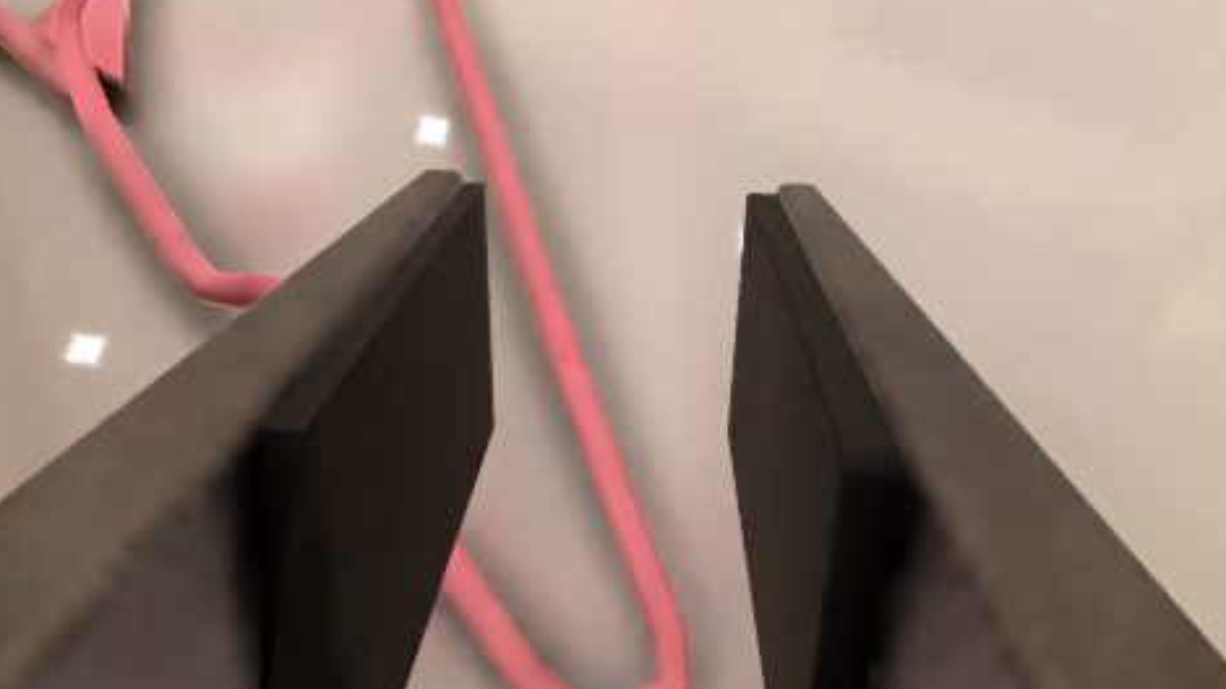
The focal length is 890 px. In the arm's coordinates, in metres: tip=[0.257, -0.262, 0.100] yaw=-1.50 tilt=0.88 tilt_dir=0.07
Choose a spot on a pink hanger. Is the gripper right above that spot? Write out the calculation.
Pink hanger: at (82, 43)
Where the gripper would land: (619, 452)
Offset right in the picture ~ -0.098 m
Offset up in the picture ~ 0.069 m
Picture right, in the arm's axes = (cos(yaw), sin(yaw)) = (cos(-1.50), sin(-1.50)) = (0.071, -0.997)
Picture up, in the arm's axes = (-sin(yaw), cos(yaw)) = (0.997, 0.071)
Move = offset right * picture right + offset up * picture up = -0.098 * (0.071, -0.997) + 0.069 * (0.997, 0.071) = (0.062, 0.103) m
Target = tip + move = (0.257, -0.262) + (0.062, 0.103) = (0.319, -0.159) m
Length of the move = sqrt(0.062**2 + 0.103**2) = 0.120 m
Lined up (within 0.02 m)? 0.120 >= 0.02, so no
